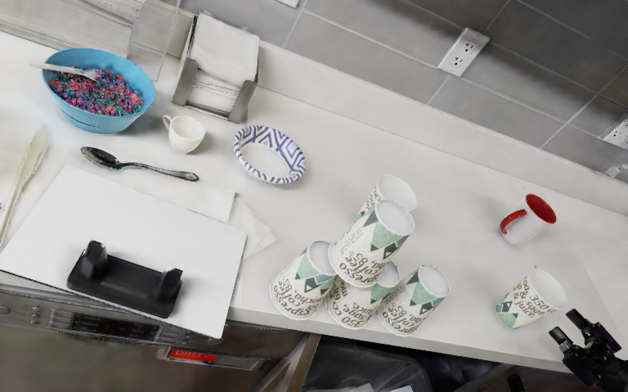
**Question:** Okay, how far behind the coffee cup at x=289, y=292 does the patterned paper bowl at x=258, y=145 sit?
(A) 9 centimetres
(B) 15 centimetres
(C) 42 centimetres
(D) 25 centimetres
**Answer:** (D) 25 centimetres

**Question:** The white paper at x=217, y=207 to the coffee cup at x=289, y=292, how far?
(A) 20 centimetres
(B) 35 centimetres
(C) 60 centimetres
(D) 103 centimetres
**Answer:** (A) 20 centimetres

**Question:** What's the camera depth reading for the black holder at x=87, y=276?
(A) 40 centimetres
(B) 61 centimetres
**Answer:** (B) 61 centimetres

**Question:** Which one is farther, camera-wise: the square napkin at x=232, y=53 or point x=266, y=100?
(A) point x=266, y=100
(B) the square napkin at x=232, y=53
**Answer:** (A) point x=266, y=100

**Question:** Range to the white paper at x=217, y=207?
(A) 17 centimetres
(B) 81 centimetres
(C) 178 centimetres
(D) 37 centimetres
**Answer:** (B) 81 centimetres

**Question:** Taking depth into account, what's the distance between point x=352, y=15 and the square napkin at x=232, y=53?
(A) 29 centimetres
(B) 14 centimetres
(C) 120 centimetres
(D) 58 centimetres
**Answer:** (A) 29 centimetres

